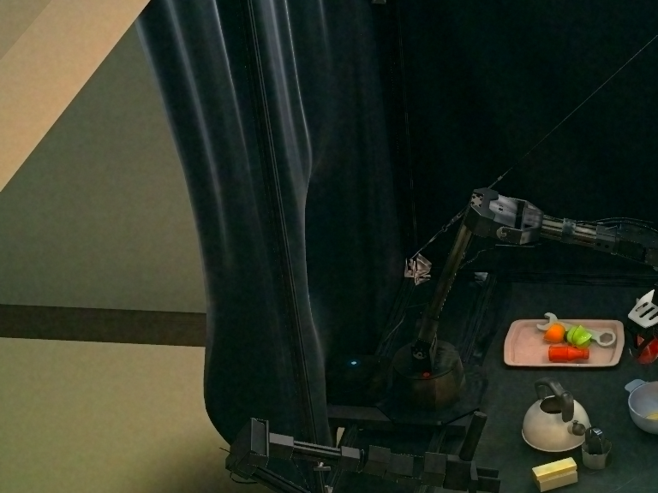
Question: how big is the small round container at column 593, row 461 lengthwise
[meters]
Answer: 0.08 m

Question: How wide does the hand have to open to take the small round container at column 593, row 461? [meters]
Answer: 0.05 m

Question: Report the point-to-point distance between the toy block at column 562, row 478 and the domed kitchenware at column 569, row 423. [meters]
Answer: 0.12 m

